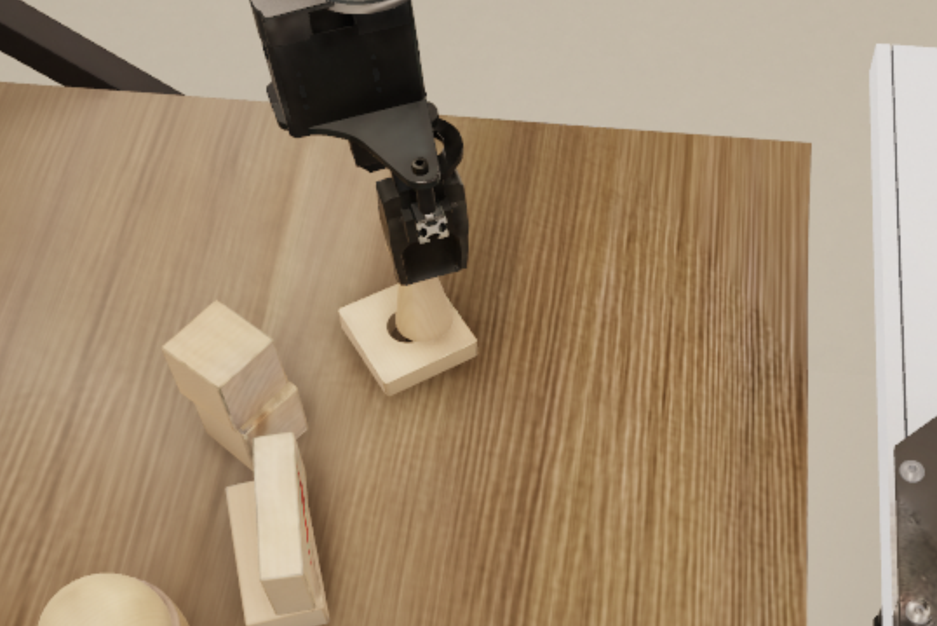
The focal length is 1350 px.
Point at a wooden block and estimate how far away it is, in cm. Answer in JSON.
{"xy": [277, 452], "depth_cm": 49.8}
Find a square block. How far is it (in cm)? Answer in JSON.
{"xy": [382, 349], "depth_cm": 56.5}
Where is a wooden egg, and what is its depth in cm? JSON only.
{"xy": [93, 621], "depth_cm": 42.2}
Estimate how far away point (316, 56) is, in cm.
41.9
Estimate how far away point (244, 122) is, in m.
0.65
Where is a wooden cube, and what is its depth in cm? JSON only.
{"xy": [227, 372], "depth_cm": 49.7}
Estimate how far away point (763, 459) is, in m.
0.56
